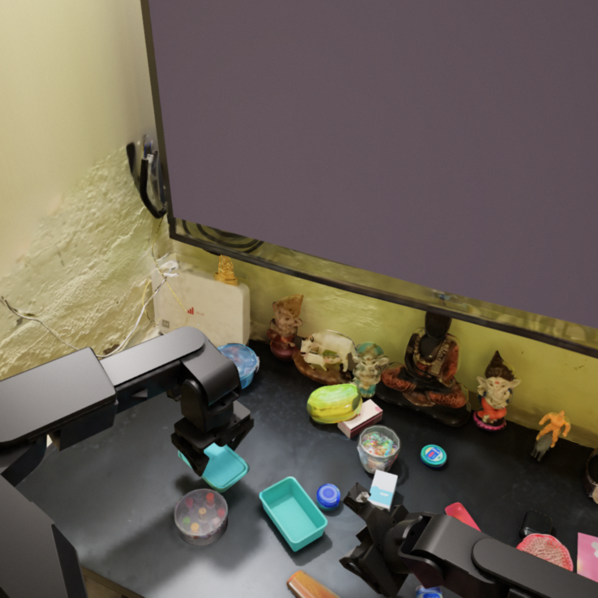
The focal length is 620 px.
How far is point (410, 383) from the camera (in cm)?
117.1
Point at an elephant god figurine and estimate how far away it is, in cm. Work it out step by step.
Location: (491, 421)
Opposite edges: (479, 385), (513, 397)
Size in the image = √((513 − 479)² + (397 − 385)²) = 36 px
Actual size ≈ 6.5 cm
Distance = focal length × actual size ÷ size in the image = 620 × 6.5 ÷ 36 = 111.9 cm
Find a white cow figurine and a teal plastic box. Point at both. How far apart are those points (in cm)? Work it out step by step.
White cow figurine: pixel (319, 360), depth ≈ 122.3 cm
Teal plastic box: pixel (285, 494), depth ≈ 103.6 cm
Offset in the image plane ≈ 21.7 cm
Depth offset = 122.3 − 103.6 = 18.7 cm
Distance = √(offset in the image plane² + depth offset²) = √(21.7² + 18.7²) = 28.6 cm
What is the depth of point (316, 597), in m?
0.900
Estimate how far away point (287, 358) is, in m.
1.286
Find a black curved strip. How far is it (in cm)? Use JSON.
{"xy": [148, 202], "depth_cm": 110.1}
